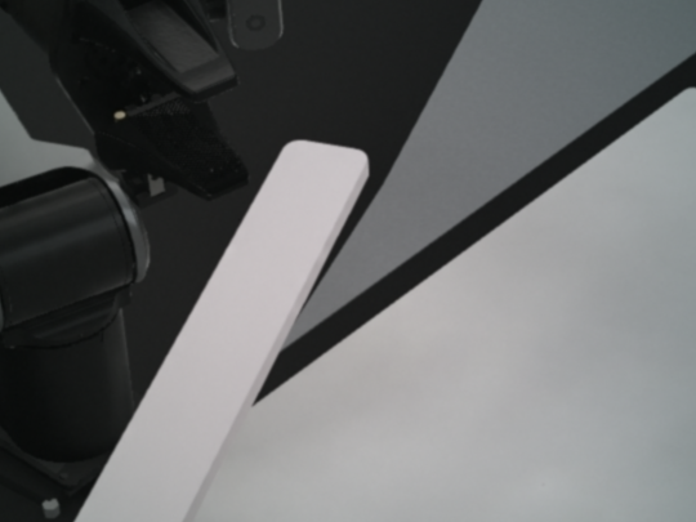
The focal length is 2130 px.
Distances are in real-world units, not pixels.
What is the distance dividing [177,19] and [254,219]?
10.4cm

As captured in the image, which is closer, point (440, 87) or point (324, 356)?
point (324, 356)

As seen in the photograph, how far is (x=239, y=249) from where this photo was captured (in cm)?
81.2

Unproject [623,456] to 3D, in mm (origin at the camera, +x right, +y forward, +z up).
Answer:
(157, 1219, -112)

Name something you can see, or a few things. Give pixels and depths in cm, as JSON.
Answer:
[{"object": "white desk lamp", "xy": [254, 307], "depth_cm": 78.7}]

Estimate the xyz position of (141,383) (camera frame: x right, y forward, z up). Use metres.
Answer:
(-0.133, 1.366, -0.079)

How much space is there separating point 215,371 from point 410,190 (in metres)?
0.772

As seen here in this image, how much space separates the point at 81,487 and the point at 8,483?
0.133 feet

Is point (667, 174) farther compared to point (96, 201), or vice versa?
point (667, 174)

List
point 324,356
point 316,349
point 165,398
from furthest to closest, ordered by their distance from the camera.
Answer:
point 316,349
point 324,356
point 165,398

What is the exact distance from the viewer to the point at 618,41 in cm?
167.5

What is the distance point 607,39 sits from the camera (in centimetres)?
167.8

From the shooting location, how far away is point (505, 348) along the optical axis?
1.293m

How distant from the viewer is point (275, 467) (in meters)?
1.213

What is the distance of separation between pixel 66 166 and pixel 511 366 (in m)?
0.305

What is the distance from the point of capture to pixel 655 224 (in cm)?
138.8

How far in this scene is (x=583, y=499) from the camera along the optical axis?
3.912ft

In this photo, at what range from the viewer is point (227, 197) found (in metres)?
1.520
